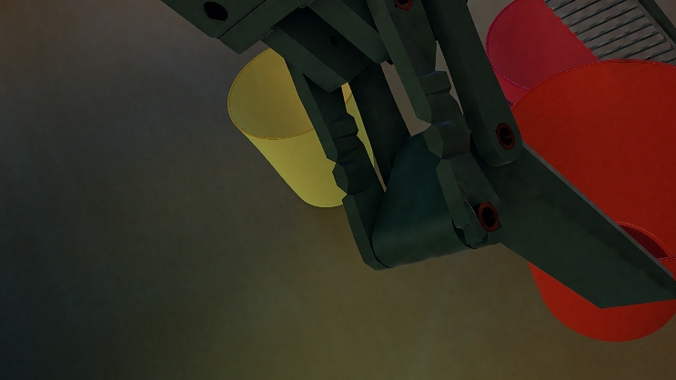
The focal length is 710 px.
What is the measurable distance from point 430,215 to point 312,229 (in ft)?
0.980

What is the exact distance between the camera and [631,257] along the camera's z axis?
0.176m

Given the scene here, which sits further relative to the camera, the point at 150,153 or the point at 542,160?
the point at 150,153

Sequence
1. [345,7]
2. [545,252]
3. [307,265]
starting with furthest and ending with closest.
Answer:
[307,265] → [545,252] → [345,7]

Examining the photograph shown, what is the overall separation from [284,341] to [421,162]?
0.264 meters

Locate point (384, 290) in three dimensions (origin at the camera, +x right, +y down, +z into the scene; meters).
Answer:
(0.026, 0.057, 0.400)

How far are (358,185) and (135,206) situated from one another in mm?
365

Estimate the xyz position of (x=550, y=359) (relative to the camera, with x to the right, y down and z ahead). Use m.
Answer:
(0.105, 0.084, 0.351)

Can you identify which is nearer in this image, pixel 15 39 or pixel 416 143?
pixel 416 143

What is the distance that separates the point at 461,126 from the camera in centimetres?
13.9

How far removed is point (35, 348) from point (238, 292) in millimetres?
136

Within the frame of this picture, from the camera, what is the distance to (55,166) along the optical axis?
21.38 inches

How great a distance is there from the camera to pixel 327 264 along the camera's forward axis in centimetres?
42.1

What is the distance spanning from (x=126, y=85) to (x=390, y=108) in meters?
0.451

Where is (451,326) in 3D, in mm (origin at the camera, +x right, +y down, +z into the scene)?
(60, 72, 376)

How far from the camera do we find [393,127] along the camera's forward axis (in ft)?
0.555

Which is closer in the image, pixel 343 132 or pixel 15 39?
pixel 343 132

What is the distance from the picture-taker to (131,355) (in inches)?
16.65

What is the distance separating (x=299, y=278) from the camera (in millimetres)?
421

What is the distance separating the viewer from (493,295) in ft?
1.245

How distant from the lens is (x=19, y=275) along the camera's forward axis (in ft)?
1.599

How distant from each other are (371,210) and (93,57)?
0.518 metres

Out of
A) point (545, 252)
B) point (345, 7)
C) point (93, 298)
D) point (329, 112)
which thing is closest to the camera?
point (345, 7)
